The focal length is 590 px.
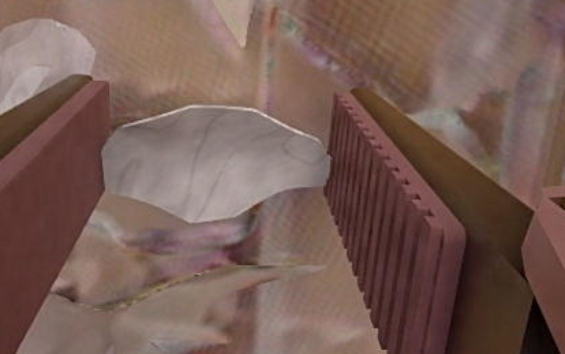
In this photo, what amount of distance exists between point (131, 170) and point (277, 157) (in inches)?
1.04

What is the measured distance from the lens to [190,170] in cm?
10.8

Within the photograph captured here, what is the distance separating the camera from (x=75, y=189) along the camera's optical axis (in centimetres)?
8.3

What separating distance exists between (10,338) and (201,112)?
0.148ft

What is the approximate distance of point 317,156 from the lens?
0.11 metres

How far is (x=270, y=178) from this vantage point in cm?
11.2

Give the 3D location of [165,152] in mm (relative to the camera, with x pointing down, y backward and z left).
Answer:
(-4, -103, 21)

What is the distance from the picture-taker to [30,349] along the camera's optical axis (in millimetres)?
126

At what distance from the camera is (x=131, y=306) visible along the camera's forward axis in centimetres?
12.8

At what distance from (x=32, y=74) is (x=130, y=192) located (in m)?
0.04

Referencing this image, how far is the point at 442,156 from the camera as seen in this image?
73 mm

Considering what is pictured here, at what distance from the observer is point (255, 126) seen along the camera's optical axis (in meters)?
0.10

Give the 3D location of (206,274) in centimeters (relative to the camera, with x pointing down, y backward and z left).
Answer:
(2.0, -12.6, 1.7)

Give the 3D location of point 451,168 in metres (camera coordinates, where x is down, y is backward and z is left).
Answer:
(-0.001, -0.069, -0.018)

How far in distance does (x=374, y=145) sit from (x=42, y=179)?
0.04 m

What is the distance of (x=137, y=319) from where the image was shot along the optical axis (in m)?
0.13
